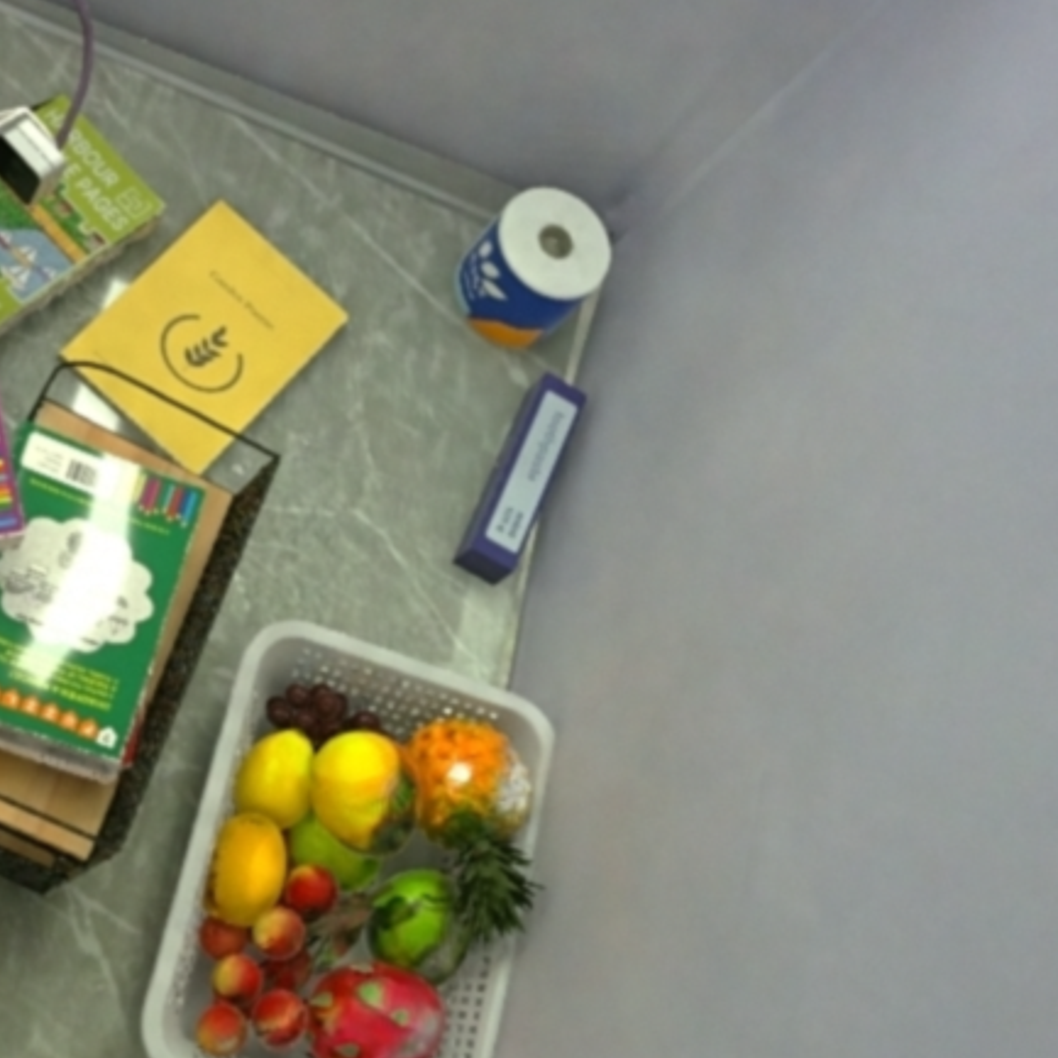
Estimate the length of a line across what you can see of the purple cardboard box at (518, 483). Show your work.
Physical size ≈ 19.4 cm
Endpoints: (478, 576), (563, 381)
Apparent size = √((563 - 478)² + (576 - 381)²) = 213 px
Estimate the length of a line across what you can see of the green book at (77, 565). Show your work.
Physical size ≈ 20.0 cm
Endpoints: (16, 732), (117, 457)
Apparent size = √((117 - 16)² + (732 - 457)²) = 293 px
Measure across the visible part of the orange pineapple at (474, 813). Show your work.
Physical size ≈ 16.7 cm
Endpoints: (460, 718), (493, 932)
Apparent size = √((493 - 460)² + (932 - 718)²) = 217 px
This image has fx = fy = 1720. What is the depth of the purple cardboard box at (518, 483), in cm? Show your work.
Depth = focal length · physical size / apparent size = 1720 · 19.4 / 213 = 156.7 cm
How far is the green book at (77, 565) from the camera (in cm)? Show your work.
Depth = focal length · physical size / apparent size = 1720 · 20.0 / 293 = 117.4 cm
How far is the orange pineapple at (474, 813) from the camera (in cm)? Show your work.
Depth = focal length · physical size / apparent size = 1720 · 16.7 / 217 = 132.4 cm
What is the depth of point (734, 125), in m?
1.434
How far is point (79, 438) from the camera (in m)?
1.222
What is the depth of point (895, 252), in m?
1.087
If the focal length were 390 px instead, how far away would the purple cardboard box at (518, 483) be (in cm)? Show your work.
Depth = focal length · physical size / apparent size = 390 · 19.4 / 213 = 35.5 cm
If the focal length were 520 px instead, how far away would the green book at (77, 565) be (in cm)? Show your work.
Depth = focal length · physical size / apparent size = 520 · 20.0 / 293 = 35.5 cm
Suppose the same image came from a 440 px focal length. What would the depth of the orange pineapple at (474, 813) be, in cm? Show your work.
Depth = focal length · physical size / apparent size = 440 · 16.7 / 217 = 33.9 cm
